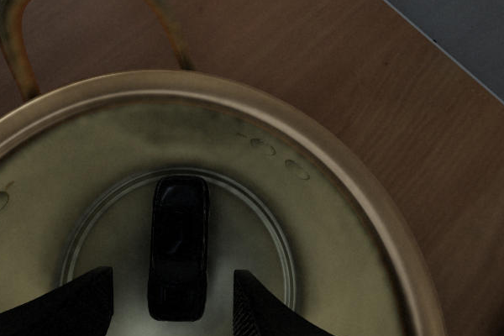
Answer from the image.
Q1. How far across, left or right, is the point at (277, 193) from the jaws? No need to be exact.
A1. Right by 2 inches

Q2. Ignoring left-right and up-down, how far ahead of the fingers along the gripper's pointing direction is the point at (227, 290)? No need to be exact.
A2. Around 1 inch

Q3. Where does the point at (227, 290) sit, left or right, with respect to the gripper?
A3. Right

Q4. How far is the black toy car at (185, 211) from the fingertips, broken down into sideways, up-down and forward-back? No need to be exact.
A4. Right by 0 inches, then up by 1 inch, then forward by 1 inch

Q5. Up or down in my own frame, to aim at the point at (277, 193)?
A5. Up

